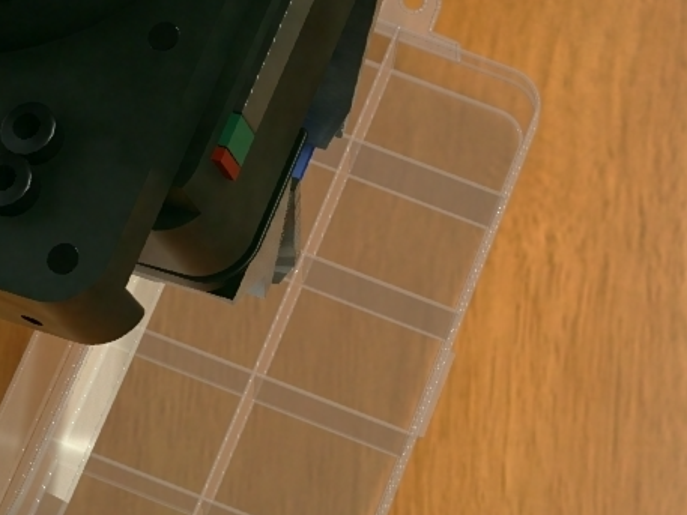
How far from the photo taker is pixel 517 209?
0.402 meters

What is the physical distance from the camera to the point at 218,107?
0.211 m

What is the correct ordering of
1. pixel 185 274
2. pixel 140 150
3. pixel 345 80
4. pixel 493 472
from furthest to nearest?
pixel 493 472, pixel 345 80, pixel 185 274, pixel 140 150

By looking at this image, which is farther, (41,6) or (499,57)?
(499,57)

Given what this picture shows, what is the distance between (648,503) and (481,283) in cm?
5.4

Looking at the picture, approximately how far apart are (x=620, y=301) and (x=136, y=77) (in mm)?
207

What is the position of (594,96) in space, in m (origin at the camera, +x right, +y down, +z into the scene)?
(0.051, -0.033, 0.409)

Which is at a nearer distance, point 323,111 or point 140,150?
point 140,150

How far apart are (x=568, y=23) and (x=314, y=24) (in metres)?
0.193

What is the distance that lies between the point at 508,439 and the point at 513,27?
85 mm

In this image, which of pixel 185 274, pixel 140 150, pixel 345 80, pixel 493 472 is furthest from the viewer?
pixel 493 472

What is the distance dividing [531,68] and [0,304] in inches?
8.63

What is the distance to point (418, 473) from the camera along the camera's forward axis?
0.388 meters

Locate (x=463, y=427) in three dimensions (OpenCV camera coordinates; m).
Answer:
(0.023, 0.033, 0.391)

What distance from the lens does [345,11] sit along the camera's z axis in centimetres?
23.4

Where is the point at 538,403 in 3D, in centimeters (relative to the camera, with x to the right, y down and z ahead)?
(3.8, 2.8, 39.2)

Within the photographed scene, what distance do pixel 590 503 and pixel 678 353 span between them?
0.035m

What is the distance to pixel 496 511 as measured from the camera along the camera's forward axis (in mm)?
387

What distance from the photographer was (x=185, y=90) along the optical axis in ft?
0.674

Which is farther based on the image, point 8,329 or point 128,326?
point 8,329

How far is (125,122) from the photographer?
0.206 m

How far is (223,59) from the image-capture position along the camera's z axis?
212 millimetres

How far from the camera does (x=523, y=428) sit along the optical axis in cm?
39.1
